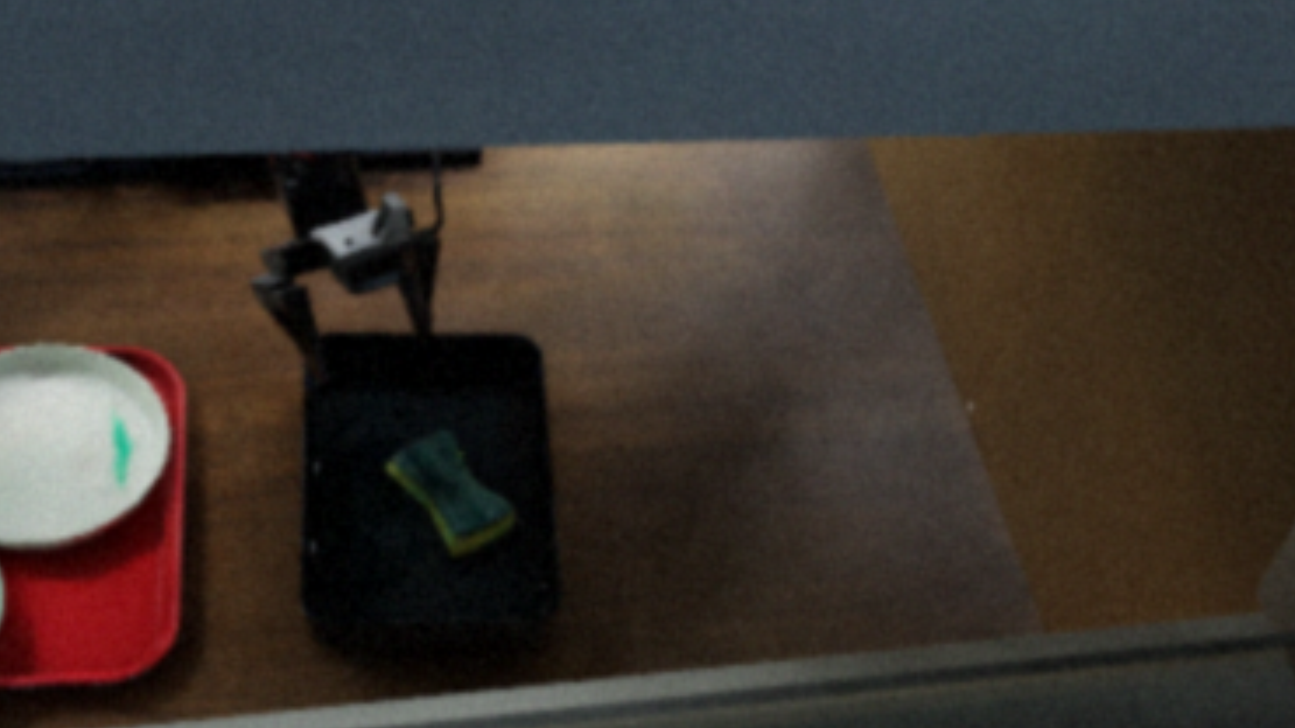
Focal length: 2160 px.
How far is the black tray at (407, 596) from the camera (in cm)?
159.2
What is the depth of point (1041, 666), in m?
1.126
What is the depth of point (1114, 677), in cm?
115.6
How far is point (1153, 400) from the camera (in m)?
1.427
